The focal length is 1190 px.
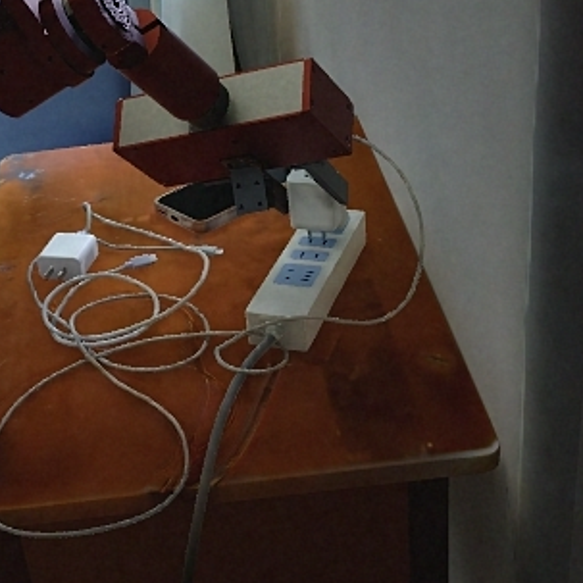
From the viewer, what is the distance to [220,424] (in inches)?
32.65

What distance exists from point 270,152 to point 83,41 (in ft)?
0.626

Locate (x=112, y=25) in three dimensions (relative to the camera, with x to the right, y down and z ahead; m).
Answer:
(-0.109, -0.161, 0.727)

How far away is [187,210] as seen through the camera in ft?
3.742

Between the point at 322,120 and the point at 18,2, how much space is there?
225mm

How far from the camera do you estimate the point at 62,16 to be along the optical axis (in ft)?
2.405

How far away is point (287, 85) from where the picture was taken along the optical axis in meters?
0.832

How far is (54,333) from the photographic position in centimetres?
98.7

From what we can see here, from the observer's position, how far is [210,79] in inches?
32.29

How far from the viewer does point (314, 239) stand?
103.5 centimetres

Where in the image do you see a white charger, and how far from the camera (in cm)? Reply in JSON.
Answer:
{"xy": [74, 256], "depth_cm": 105.4}

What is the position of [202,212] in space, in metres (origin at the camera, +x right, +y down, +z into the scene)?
(-0.084, -0.075, 1.135)

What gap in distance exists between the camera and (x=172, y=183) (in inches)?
36.97

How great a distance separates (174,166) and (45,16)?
0.202m

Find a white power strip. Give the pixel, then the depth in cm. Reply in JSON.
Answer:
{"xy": [289, 291], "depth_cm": 96.4}
